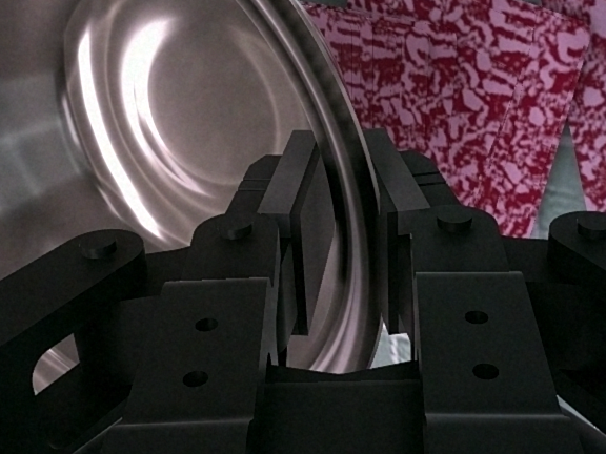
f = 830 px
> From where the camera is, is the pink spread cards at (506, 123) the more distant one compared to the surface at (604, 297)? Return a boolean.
True
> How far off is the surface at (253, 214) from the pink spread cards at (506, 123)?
Around 12.7 centimeters, point to point.
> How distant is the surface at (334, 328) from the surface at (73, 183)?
Looks like 9.9 centimeters.
